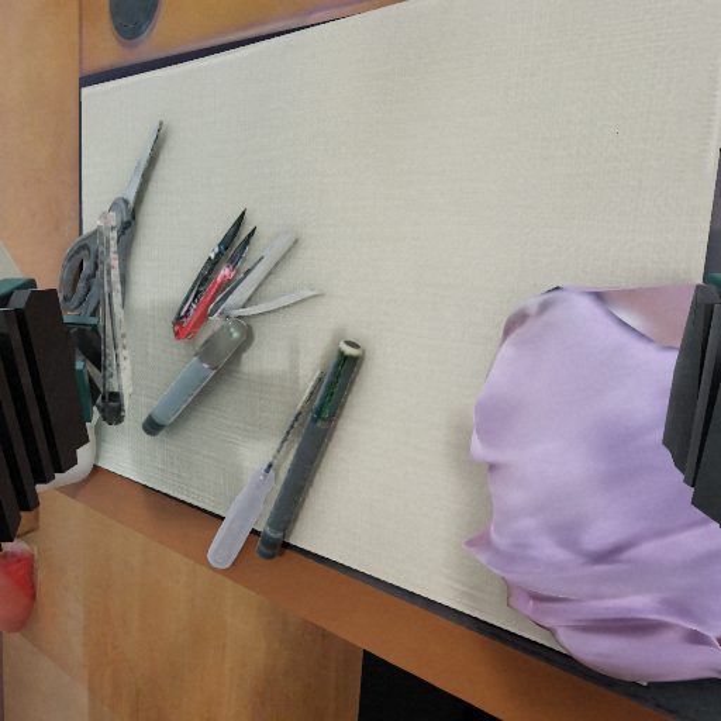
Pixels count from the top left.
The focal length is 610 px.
[INFO] axial distance tip to the spot at (313, 437): 0.223 meters
[INFO] fingertips to the black marker near (295, 492): 0.289 meters
[INFO] fingertip plane to the grey marker near (183, 385): 0.286 meters
[INFO] side shift to align with the grey marker near (183, 385): 0.125 meters left
[INFO] end effector line-up move for the pale lavender handled screwdriver: 0.068 meters left and 0.187 meters down
[INFO] the spot at (313, 437) lateral side relative to the gripper: Left
[INFO] lateral gap from the gripper to the spot at (511, 397): 0.051 meters right
[INFO] L/R of the spot at (665, 313) w.r.t. gripper: Right
